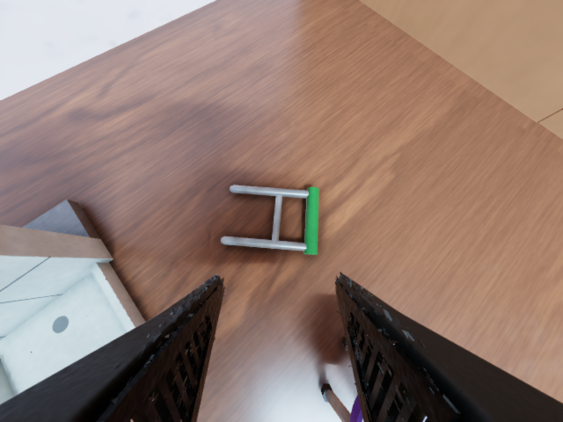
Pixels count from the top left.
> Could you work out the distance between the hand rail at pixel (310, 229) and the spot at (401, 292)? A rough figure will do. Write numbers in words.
Ten centimetres.
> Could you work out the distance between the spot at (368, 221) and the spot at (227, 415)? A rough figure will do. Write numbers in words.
Nineteen centimetres.
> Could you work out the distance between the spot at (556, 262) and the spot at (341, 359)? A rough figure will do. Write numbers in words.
Twenty-two centimetres.
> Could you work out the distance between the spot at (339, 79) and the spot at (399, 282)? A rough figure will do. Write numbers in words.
Twenty-four centimetres.
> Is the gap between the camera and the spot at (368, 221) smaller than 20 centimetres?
Yes.
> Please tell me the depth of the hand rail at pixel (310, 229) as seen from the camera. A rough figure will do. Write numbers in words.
Sixteen centimetres.
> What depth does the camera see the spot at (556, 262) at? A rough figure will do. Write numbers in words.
Seventeen centimetres.
